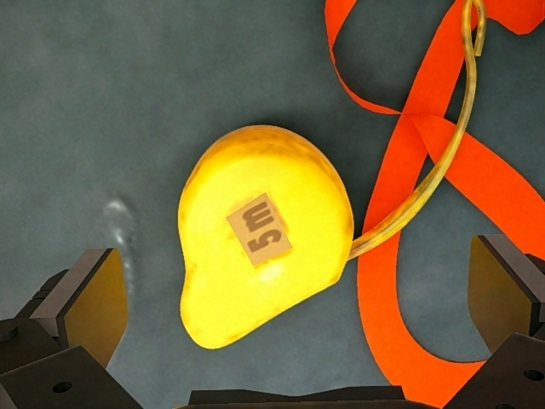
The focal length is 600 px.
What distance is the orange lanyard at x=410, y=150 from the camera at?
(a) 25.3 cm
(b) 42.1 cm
(a)
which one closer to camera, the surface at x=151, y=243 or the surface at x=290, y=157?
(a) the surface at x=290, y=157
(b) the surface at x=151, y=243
(a)
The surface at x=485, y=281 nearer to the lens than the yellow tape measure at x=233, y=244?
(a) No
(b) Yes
(b)
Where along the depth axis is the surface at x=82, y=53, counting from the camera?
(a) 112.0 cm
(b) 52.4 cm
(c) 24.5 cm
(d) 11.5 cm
(c)
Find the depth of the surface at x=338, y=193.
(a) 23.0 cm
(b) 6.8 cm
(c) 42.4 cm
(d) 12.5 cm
(a)
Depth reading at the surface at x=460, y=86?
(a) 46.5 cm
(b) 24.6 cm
(b)
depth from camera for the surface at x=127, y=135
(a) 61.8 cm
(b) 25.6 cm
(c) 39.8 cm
(b)
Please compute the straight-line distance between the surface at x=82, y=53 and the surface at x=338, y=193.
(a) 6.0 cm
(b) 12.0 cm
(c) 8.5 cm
(b)
